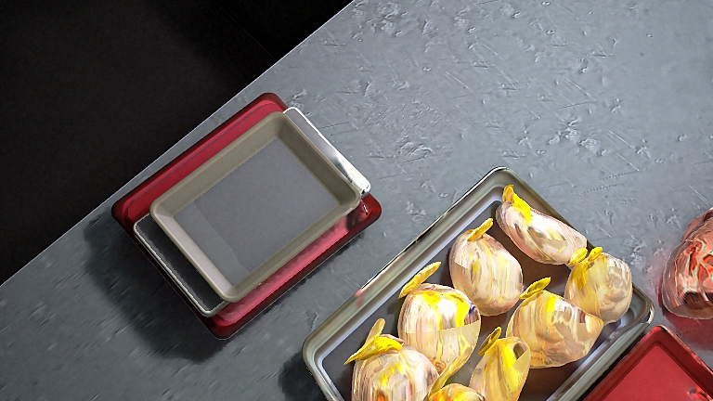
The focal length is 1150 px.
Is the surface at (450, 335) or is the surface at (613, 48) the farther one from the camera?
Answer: The surface at (613, 48).
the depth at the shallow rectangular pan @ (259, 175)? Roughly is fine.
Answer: Around 6 feet.
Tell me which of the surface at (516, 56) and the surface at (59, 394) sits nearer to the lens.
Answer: The surface at (59, 394).
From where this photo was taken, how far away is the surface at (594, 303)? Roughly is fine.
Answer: Around 6 feet.
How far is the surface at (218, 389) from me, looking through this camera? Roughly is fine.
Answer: Around 6 feet.
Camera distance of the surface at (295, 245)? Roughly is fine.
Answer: Around 6 feet.
